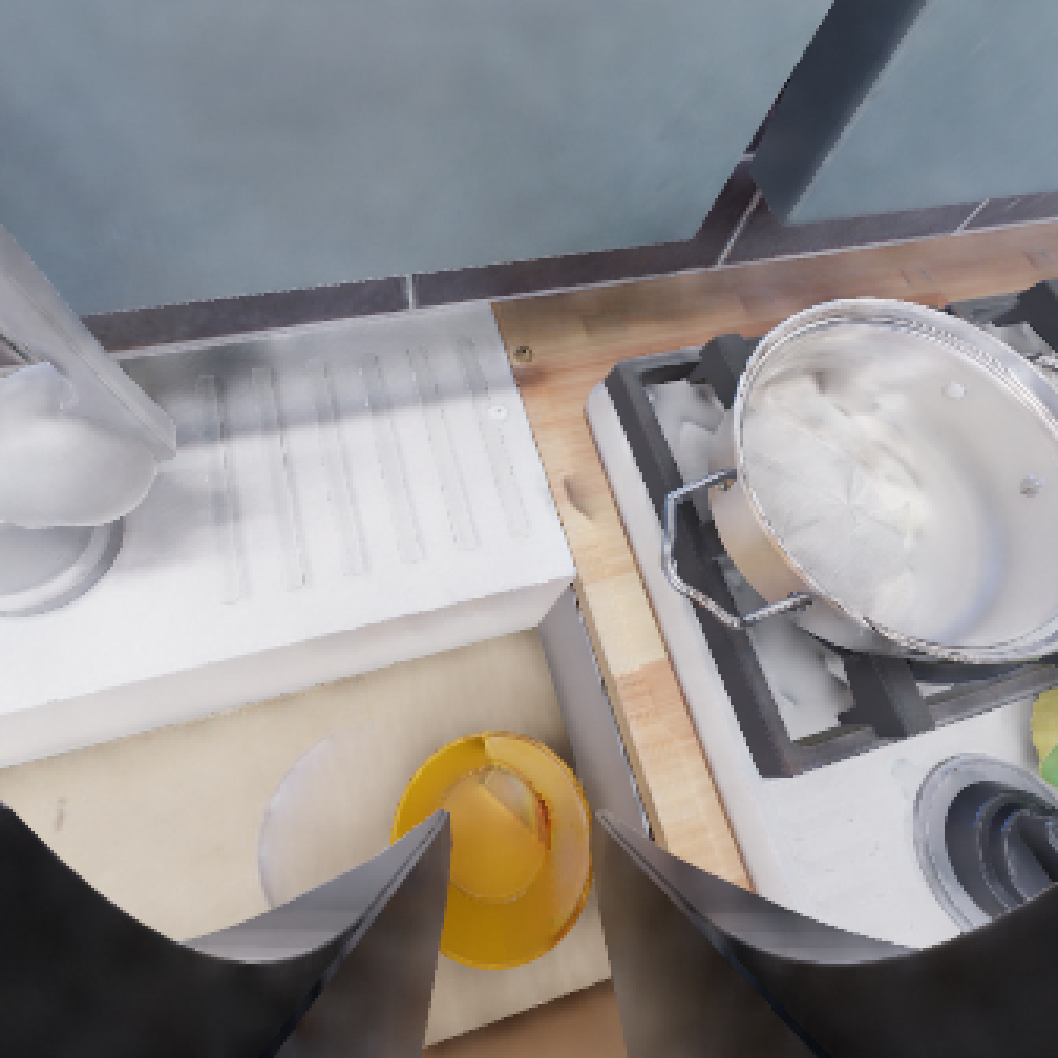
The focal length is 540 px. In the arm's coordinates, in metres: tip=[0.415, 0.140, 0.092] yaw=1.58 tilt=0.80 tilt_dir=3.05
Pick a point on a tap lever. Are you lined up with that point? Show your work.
Tap lever: pixel (86, 445)
Spot straight below the gripper: (486, 781)
Offset right in the picture ≈ -0.097 m
Offset up in the picture ≈ 0.079 m
Picture right, in the arm's axes = (cos(yaw), sin(yaw)) = (cos(1.58), sin(1.58)) = (-0.009, 1.000)
Picture up, in the arm's axes = (-sin(yaw), cos(yaw)) = (-1.000, -0.009)
Move = offset right * picture right + offset up * picture up = -0.097 * (-0.009, 1.000) + 0.079 * (-1.000, -0.009) = (-0.078, -0.098) m
Target = tip + move = (0.415, 0.140) + (-0.078, -0.098) = (0.337, 0.042) m
Distance to move = sqrt((-0.078)^2 + (-0.098)^2) = 0.125 m
Lined up (within 0.02 m)? 0.125 >= 0.02, so no
